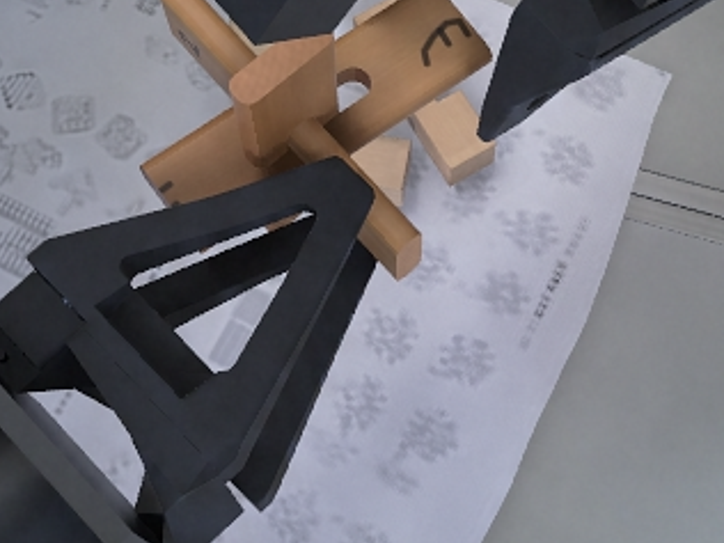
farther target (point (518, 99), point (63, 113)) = Point (63, 113)
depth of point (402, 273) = 39 cm
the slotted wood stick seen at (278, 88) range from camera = 35 cm
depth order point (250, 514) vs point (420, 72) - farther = Point (250, 514)
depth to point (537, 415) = 55 cm
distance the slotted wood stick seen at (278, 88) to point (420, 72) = 6 cm
